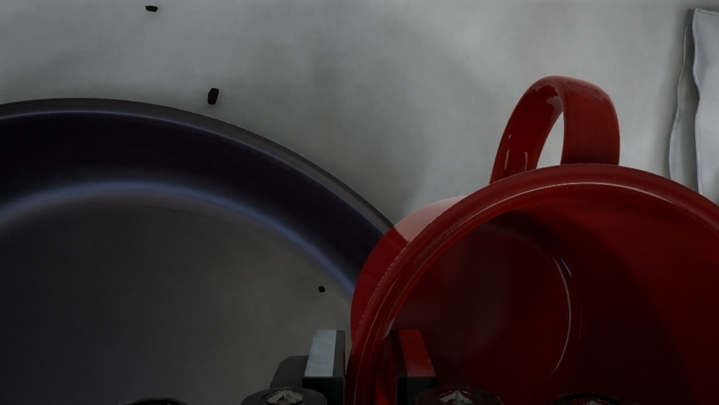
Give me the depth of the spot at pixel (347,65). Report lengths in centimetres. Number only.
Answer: 27.1
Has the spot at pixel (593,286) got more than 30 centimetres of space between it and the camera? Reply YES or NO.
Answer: NO
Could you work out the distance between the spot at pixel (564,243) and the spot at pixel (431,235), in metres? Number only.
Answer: 0.092
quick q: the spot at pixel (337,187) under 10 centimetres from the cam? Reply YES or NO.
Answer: NO
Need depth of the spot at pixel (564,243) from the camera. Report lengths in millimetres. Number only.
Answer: 187
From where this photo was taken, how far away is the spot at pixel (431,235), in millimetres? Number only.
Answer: 110
